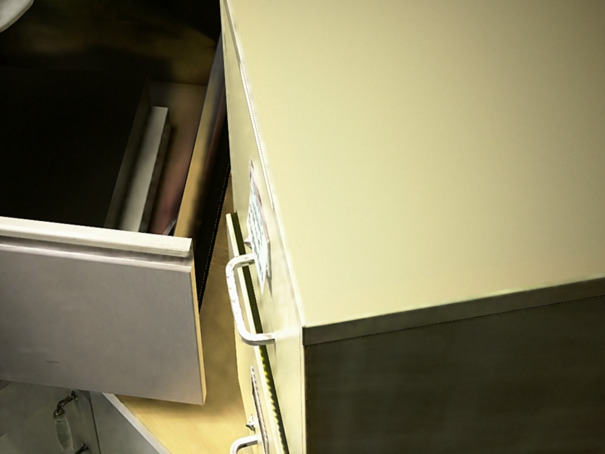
How far away from the viewer does the spot at (224, 159) sit (centimetres)? Return JSON. Answer: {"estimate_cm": 247}
nearer the camera? the spot at (405, 113) or the long narrow bar at (137, 197)
Return JSON. Answer: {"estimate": "spot at (405, 113)"}
how far away is the spot at (534, 237) from the camera in this shot
Measure in centimetres. Return JSON. Answer: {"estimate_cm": 157}
Which would the camera see as farther away: the spot at (445, 75) or the spot at (225, 211)? Return JSON. Answer: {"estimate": "spot at (225, 211)"}
From where this photo was taken, how far away is the spot at (48, 120) (centimetres)? Return JSON. Answer: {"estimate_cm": 244}
